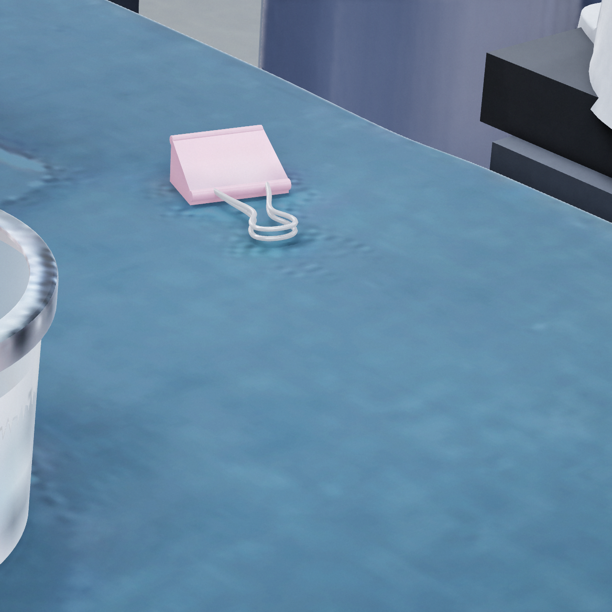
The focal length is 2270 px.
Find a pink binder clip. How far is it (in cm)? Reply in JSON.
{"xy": [245, 150], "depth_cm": 68.1}
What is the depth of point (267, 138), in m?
0.686
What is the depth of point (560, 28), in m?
0.883
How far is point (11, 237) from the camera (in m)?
0.506
